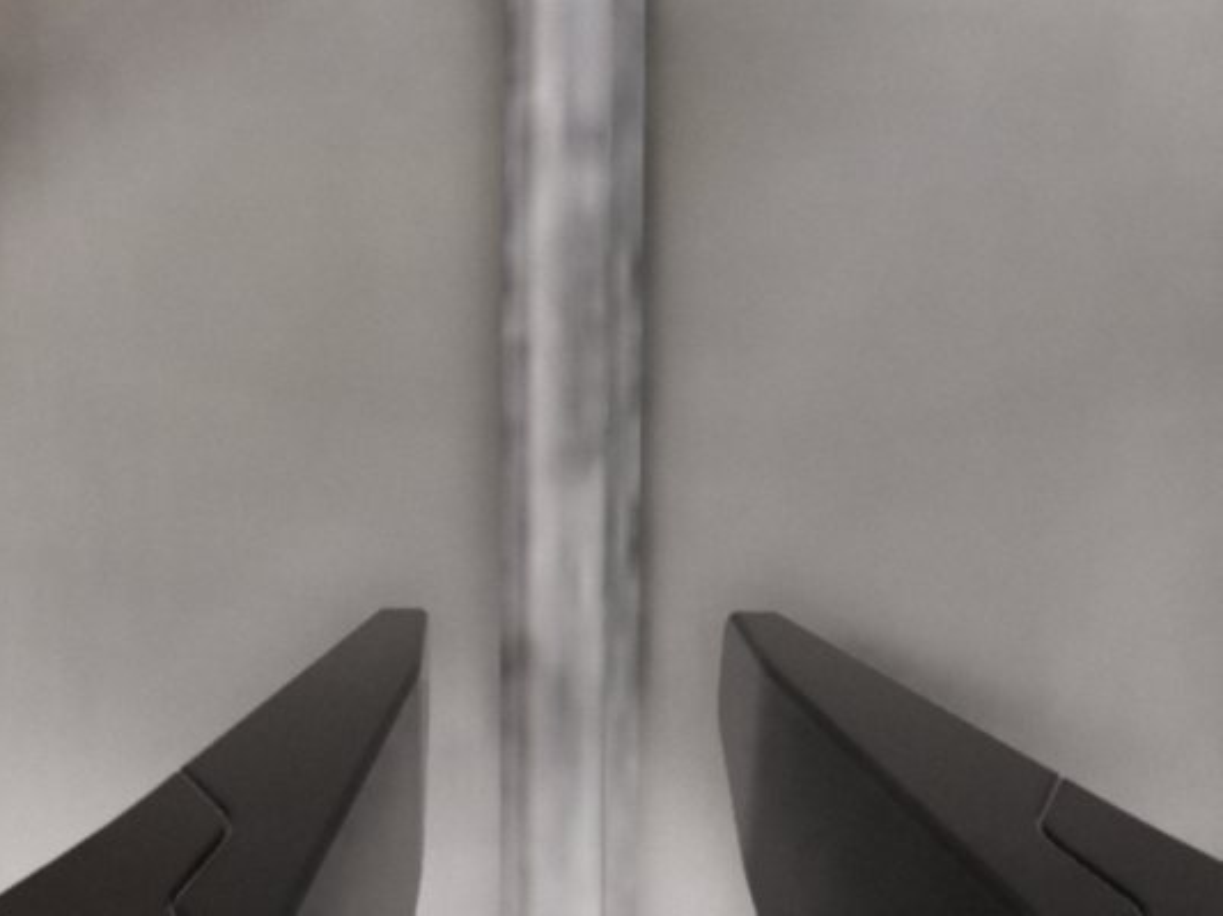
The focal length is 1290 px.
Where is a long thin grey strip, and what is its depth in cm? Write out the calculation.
Position in the image: (595, 120)
Edge pixels: (500, 456), (639, 457)
Span in pixels = sqrt((639 - 500)^2 + (457 - 456)^2) = 139 px
Actual span ≈ 1.3 cm
Distance = focal length * actual span / span in pixels = 1290 * 1.3 / 139 = 12.1 cm
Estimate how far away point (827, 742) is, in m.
0.08
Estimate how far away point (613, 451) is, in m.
0.12
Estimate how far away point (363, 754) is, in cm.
7.6
